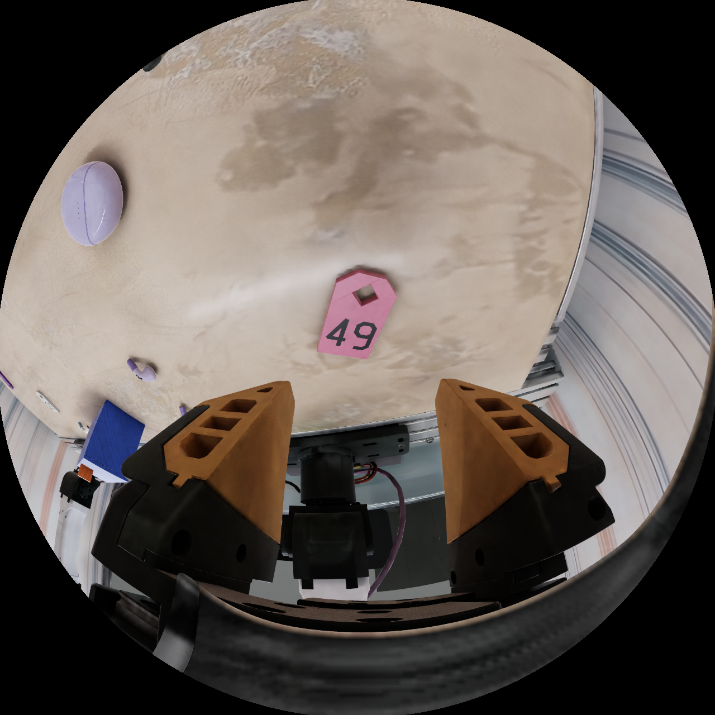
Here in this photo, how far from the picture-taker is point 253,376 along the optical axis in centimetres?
18.6

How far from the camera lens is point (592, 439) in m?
0.187

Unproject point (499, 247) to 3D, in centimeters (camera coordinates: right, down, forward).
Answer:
(8.5, -6.6, 12.2)

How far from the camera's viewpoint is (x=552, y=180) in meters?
0.086

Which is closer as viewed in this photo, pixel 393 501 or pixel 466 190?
pixel 466 190

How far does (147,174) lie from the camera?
6.9 cm

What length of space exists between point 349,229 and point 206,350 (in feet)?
0.432

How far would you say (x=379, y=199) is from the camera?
102 mm

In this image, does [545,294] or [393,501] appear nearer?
[545,294]

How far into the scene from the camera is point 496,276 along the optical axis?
0.137m

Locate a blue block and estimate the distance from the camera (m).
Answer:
[99, 456], 0.160 m

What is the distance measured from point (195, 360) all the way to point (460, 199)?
20.8cm

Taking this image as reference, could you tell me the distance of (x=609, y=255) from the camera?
5.19 inches

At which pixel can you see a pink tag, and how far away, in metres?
(338, 333), 0.155 metres

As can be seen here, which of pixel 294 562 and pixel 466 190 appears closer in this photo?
pixel 466 190

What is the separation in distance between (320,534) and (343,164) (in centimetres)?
26.0

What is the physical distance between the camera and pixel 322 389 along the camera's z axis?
0.675 ft

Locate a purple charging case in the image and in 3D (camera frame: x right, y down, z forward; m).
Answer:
(114, 217), at (-0.127, -0.073, 0.069)

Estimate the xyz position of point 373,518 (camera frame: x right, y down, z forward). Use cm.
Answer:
(11.6, 117.8, 155.4)

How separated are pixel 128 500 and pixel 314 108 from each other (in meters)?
0.141
